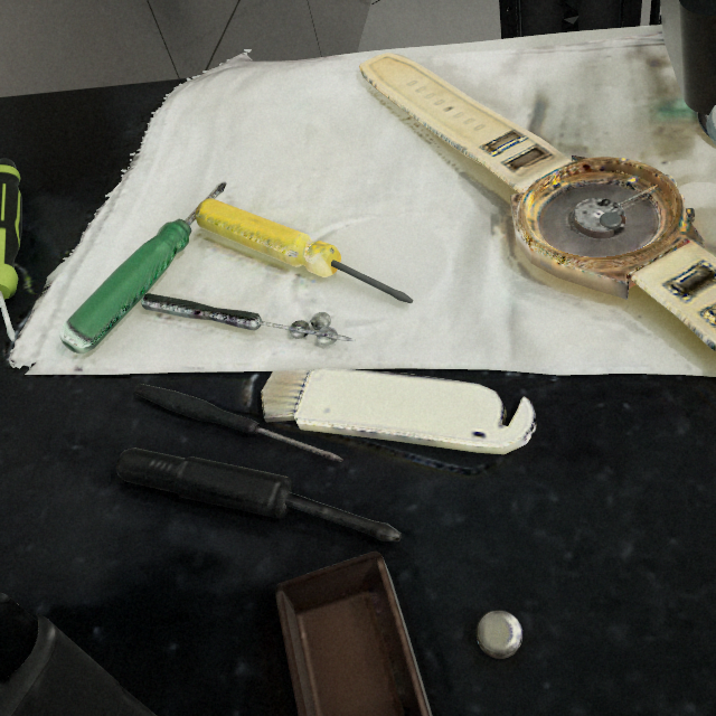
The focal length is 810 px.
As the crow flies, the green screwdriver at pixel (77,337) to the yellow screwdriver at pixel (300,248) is 8.1 cm.
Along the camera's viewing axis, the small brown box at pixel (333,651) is 19.8 cm out.
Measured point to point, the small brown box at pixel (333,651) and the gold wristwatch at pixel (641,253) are 14.5 cm apart.
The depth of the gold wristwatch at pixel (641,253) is 24.2 cm.
